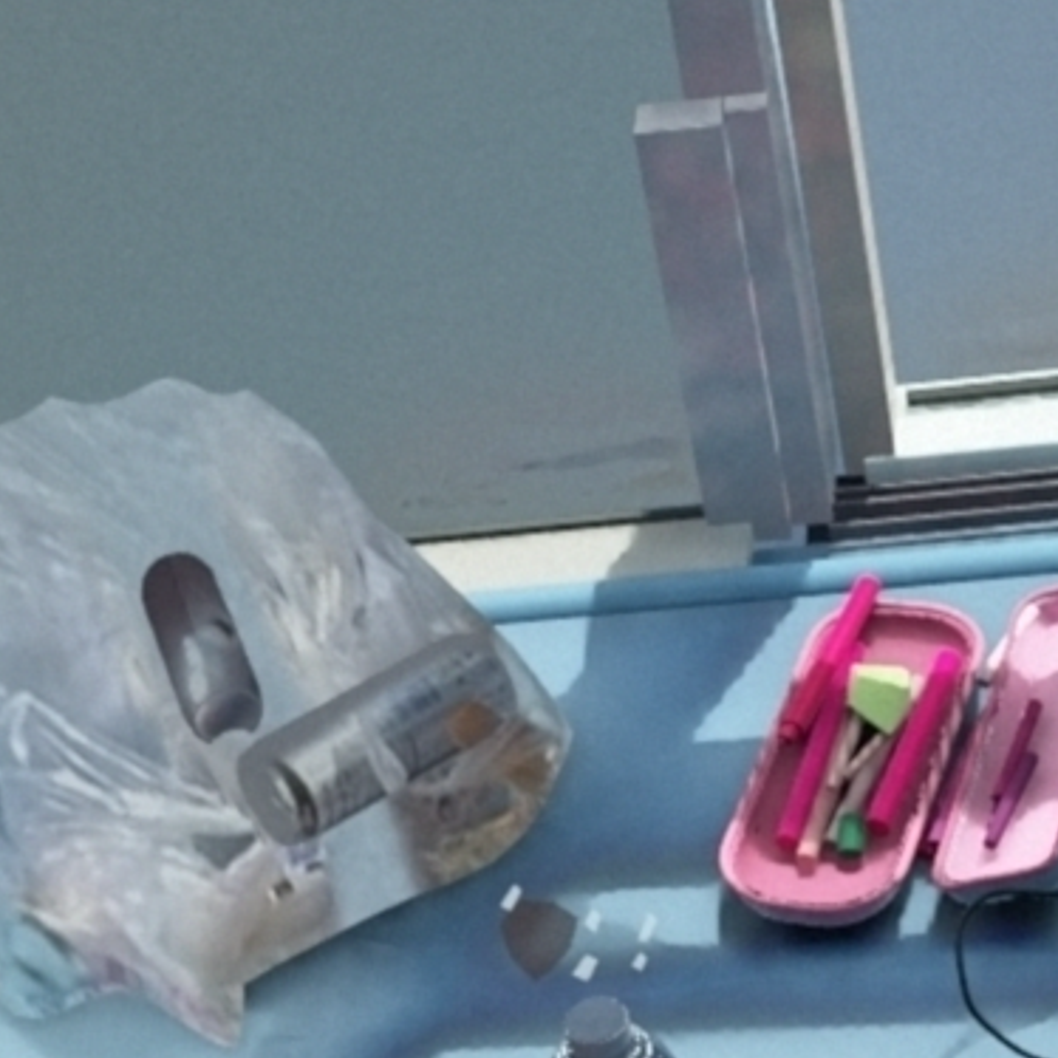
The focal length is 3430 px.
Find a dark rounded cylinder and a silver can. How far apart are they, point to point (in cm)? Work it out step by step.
Dark rounded cylinder: at (202, 629), depth ≈ 181.2 cm
Silver can: at (411, 708), depth ≈ 176.2 cm
Offset in the image plane ≈ 11.9 cm
Depth offset = 181.2 - 176.2 = 5.0 cm
Distance = sqrt(offset in the image plane^2 + depth offset^2) = sqrt(11.9^2 + 5.0^2) = 12.9 cm
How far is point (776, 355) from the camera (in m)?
1.933
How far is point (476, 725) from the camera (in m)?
1.781
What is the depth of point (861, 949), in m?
1.714
